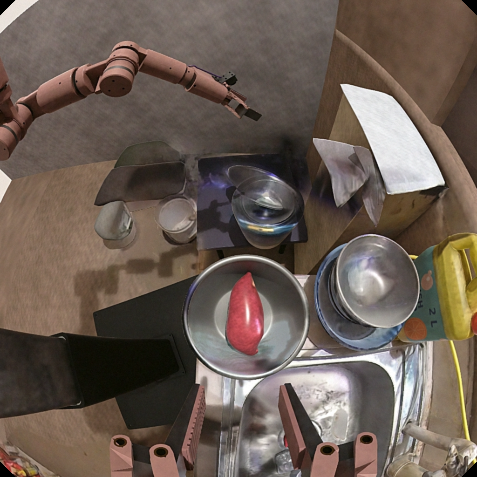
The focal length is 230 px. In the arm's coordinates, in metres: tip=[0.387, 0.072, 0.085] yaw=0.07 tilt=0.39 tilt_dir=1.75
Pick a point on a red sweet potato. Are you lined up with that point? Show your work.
Red sweet potato: at (238, 329)
Going straight down, the gripper lands at: (245, 372)
Error right in the image ~ -0.008 m
Error up in the image ~ 0.049 m
Image right, in the arm's axes = (cos(yaw), sin(yaw)) = (cos(0.07), sin(0.07)) = (0.998, 0.070)
Image up, in the arm's axes = (-sin(yaw), cos(yaw)) = (-0.070, 0.998)
Move = error right * image right + error up * image up = -0.008 * (0.998, 0.070) + 0.049 * (-0.070, 0.998) = (-0.011, 0.048) m
Target = tip + move = (0.387, 0.072) + (-0.011, 0.048) = (0.376, 0.120) m
Length of the move = sqrt((-0.011)**2 + 0.048**2) = 0.049 m
Lined up (within 0.02 m)? 0.049 >= 0.02, so no
